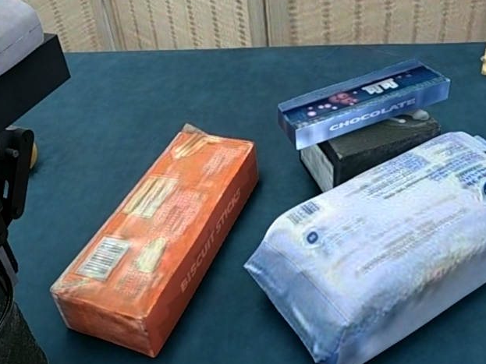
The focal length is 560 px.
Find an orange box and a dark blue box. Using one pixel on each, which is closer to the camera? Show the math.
Orange box: at (154, 276), depth ≈ 44.6 cm
Dark blue box: at (303, 121), depth ≈ 50.9 cm
Compare the depths: 44.6 < 50.9
Answer: orange box
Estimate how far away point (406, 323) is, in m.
0.407
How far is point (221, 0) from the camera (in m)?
0.907
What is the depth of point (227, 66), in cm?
80.6
